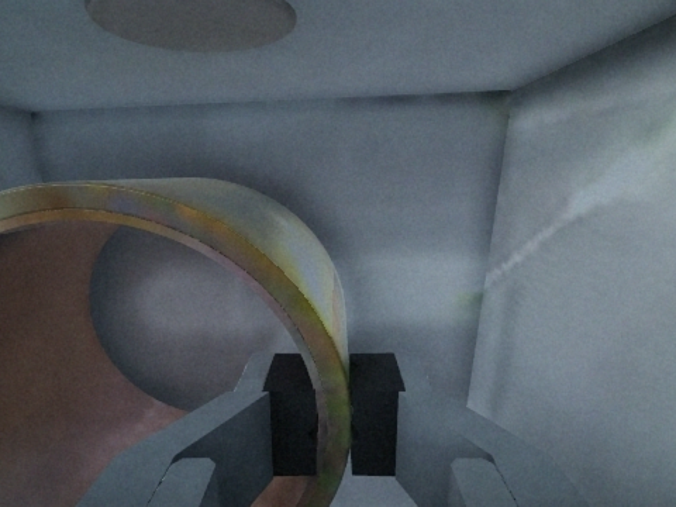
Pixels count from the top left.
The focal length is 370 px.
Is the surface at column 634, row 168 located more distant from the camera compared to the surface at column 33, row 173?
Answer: nope
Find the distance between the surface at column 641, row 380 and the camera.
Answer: Depth: 6.1 centimetres.
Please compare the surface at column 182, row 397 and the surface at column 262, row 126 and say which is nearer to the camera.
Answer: That would be the surface at column 262, row 126.
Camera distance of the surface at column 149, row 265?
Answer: Roughly 12.4 centimetres from the viewpoint.
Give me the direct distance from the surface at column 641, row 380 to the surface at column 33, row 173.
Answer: approx 16.1 centimetres
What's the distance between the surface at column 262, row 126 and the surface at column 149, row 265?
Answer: Somewhere around 6.0 centimetres.
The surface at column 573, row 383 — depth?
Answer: 7.7 centimetres.
